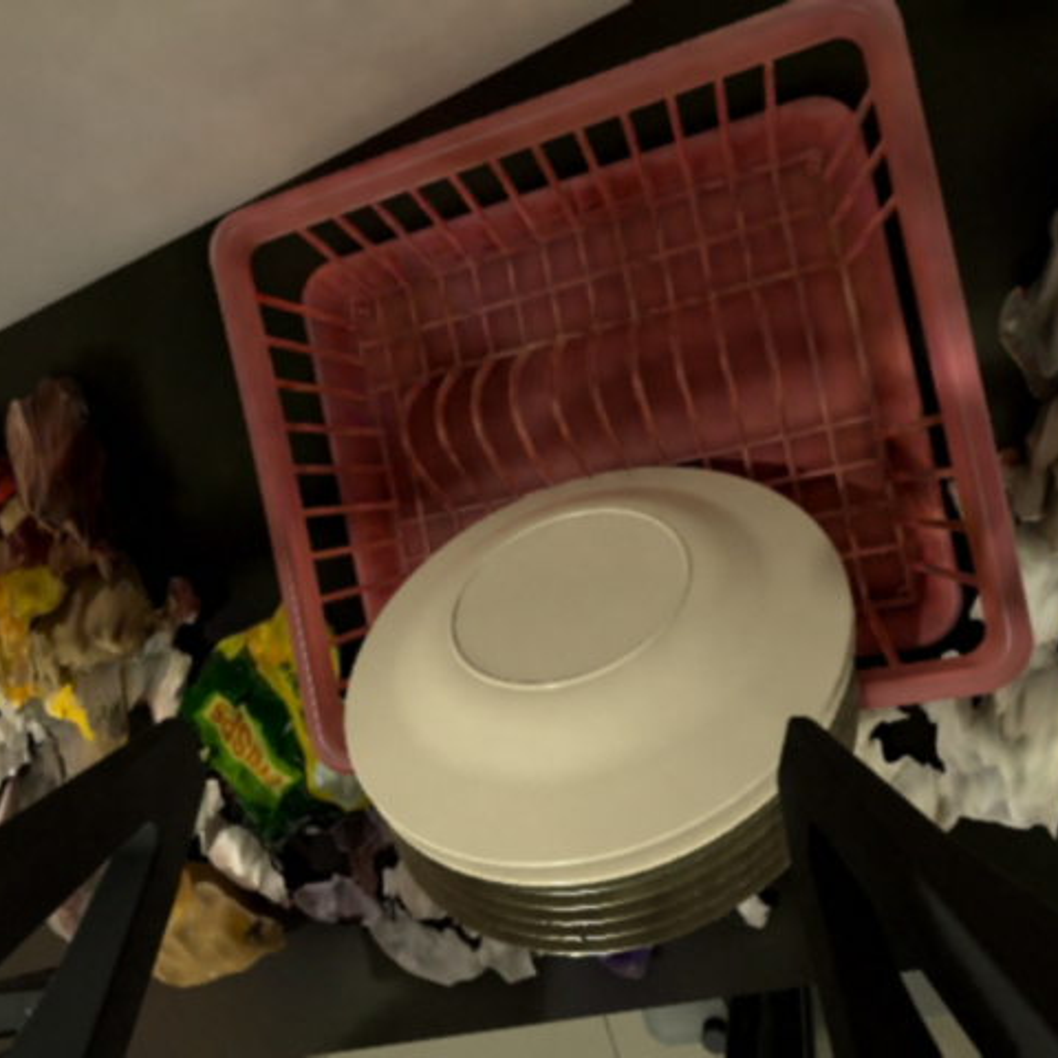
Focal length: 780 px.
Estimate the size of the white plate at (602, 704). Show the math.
True size ≈ 23.7 cm
Edges: (361, 785), (835, 548)
Size in pixels = √((835 - 361)² + (785 - 548)²) = 530 px
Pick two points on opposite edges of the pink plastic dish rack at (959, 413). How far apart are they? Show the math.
True size ≈ 35.4 cm
Edges: (258, 478), (969, 330)
Size in pixels = √((969 - 258)² + (478 - 330)²) = 726 px
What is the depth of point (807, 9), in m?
0.34
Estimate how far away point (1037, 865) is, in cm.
43.6
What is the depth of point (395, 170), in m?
0.39
